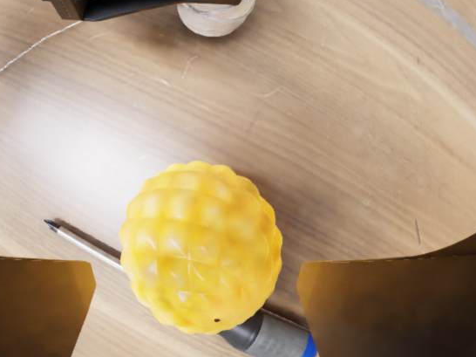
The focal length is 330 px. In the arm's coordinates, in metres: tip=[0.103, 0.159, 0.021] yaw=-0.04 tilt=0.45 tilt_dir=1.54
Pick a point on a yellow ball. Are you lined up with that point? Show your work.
Yellow ball: at (203, 229)
Going straight down, the gripper lands at: (197, 257)
Gap right in the image ≈ 0.003 m
Gap up in the image ≈ 0.011 m
Image right, in the arm's axes = (cos(yaw), sin(yaw)) = (cos(-0.04), sin(-0.04)) = (0.999, -0.040)
Image up, in the arm's axes = (-sin(yaw), cos(yaw)) = (0.040, 0.999)
Move = gap right · image right + gap up · image up = 0.003 · (0.999, -0.040) + 0.011 · (0.040, 0.999) = (0.003, 0.011) m
Goal = tip + move = (0.103, 0.159) + (0.003, 0.011) = (0.106, 0.170) m
Length of the move = √(0.003² + 0.011²) = 0.011 m
Lined up (within 0.02 m)? 0.011 < 0.02, so yes
